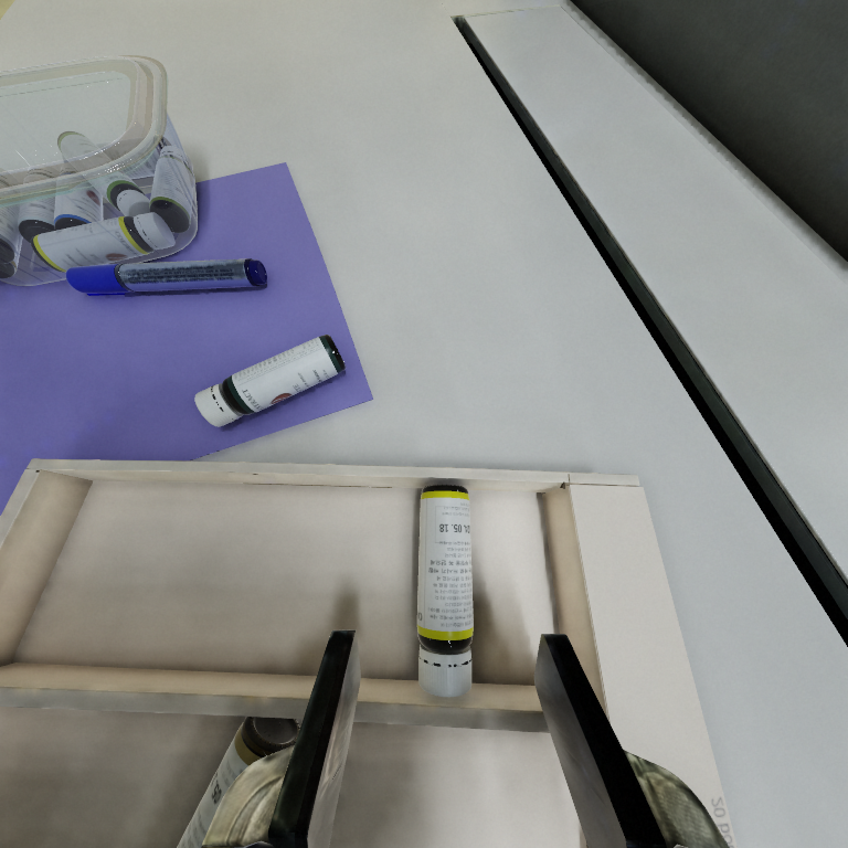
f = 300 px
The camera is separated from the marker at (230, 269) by 0.20 metres.
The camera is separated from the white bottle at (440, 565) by 0.12 metres.
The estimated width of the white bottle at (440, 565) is 0.02 metres.
